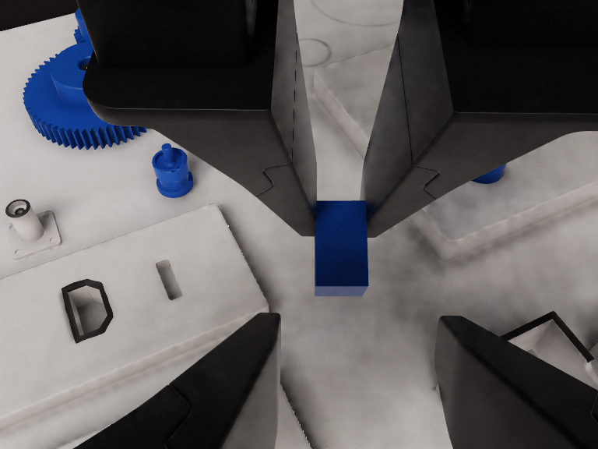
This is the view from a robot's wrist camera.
What is the true 3D distance from the small blue cylinder at (178, 178) to the spot at (65, 6)?
[A] 747 mm
[B] 165 mm
[C] 352 mm
-> [B] 165 mm
What's the depth to the spot at (191, 72)?
[A] 206 mm
[B] 91 mm
[C] 137 mm
-> [B] 91 mm
If I'm looking through this camera, how far away is the small blue cylinder at (178, 178)?
[A] 226 mm
[B] 111 mm
-> [A] 226 mm
Is it the case that the spot at (166, 298) is closer to the camera than the spot at (65, 6)?
[A] No
[B] Yes
-> [B] Yes
Looking at this photo, what's the depth of the spot at (441, 147)?
[A] 97 mm
[B] 46 mm
-> [A] 97 mm
The spot at (543, 278) is it farther from camera than the spot at (297, 429)?
[A] No
[B] Yes
-> [B] Yes
How far away from the viewer does the spot at (170, 1) sit?
[A] 43 mm
[B] 157 mm
[C] 82 mm
-> [C] 82 mm
